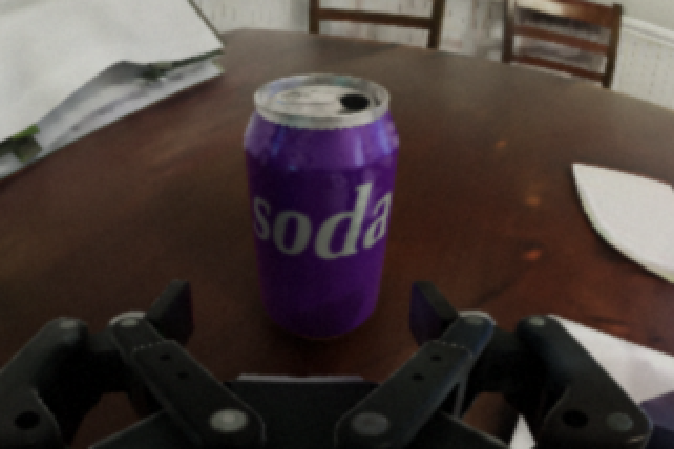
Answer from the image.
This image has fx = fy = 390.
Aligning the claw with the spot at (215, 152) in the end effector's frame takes 90 mm left and 48 mm up.
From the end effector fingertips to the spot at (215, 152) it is 261 mm.
